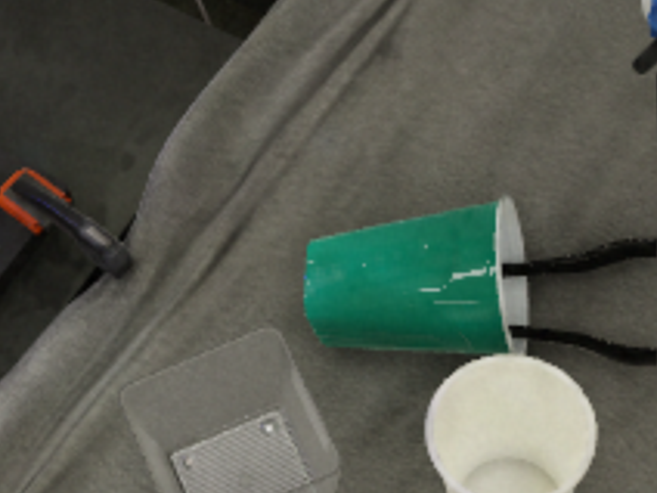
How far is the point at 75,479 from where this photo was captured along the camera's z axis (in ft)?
3.519

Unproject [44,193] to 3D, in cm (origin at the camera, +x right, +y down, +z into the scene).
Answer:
(-18.0, -3.4, 114.0)

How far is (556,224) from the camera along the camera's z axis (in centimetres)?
113.2

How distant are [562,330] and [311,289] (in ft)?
0.513

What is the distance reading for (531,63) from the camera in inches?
47.06

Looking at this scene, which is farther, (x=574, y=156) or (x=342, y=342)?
(x=574, y=156)

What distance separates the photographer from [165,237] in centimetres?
114.2

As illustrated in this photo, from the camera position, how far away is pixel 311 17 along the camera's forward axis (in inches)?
47.84

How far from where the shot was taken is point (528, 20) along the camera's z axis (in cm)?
121.2

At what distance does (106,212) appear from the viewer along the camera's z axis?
3.853ft

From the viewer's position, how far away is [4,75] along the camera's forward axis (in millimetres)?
1237

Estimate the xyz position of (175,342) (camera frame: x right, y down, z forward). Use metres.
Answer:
(-0.095, 0.060, 1.115)

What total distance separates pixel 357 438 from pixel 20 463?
0.205 m

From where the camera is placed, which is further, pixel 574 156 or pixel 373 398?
pixel 574 156

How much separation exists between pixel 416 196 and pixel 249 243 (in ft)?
0.361

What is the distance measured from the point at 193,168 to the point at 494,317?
0.239 m

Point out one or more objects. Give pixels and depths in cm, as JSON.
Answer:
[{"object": "white cup", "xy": [509, 435], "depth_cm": 103.0}, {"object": "empty clear square tray", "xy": [175, 410], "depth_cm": 105.0}, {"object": "green cup", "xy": [469, 296], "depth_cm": 102.8}]
